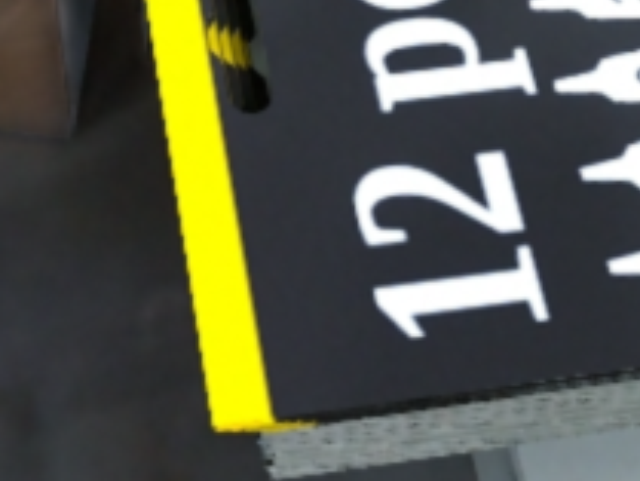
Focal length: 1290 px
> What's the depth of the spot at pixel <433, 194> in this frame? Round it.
7 inches
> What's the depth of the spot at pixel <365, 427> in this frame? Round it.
7 inches
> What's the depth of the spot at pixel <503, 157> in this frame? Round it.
7 inches
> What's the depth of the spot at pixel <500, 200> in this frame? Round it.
7 inches
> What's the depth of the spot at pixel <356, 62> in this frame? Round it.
7 inches
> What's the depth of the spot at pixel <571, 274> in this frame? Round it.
7 inches
